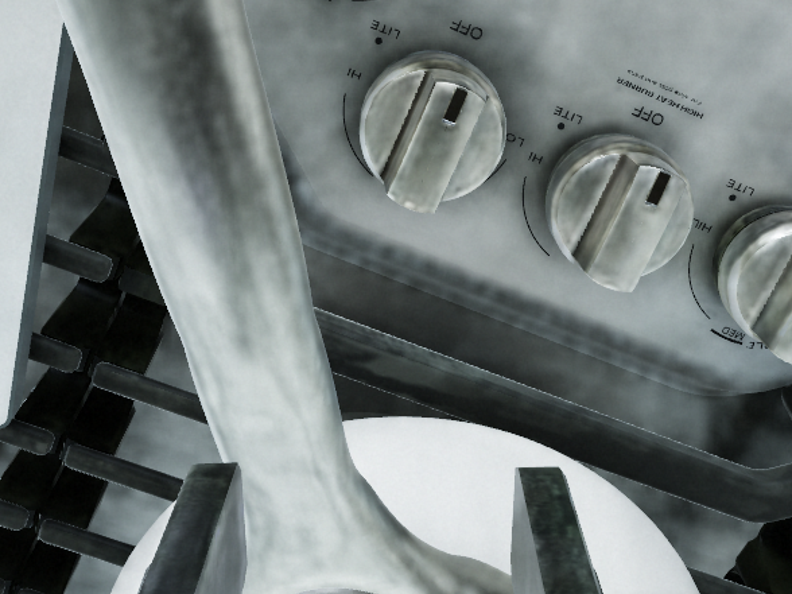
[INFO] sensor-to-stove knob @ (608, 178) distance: 266 mm
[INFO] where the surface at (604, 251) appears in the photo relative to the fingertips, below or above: above
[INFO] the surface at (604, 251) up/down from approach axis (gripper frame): 10 mm down
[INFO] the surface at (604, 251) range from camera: 257 mm
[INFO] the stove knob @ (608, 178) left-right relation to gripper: right
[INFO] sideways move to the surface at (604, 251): 62 mm right
